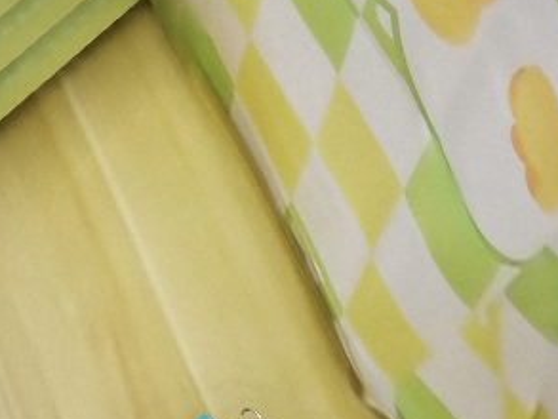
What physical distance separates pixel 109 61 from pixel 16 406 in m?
0.231

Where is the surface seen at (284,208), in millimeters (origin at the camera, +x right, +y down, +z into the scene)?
(3, -1, 1398)

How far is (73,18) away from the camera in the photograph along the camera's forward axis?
4.510 ft

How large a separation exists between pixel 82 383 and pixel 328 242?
16.0cm

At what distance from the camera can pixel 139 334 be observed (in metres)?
1.373

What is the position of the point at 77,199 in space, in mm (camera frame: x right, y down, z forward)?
(-119, -6, 1402)

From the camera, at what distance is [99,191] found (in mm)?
1407

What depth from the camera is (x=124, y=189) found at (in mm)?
1411

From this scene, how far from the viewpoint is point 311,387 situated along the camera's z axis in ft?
4.526

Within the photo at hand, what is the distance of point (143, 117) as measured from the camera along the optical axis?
1434mm

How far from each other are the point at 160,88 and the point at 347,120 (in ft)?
0.680

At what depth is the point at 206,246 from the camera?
140.5 centimetres

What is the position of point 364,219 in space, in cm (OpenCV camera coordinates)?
(4.6, 0.6, 129.3)

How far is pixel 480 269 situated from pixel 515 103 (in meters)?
0.121

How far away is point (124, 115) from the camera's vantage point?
1.432 m

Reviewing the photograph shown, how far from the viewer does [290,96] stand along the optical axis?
1328 millimetres
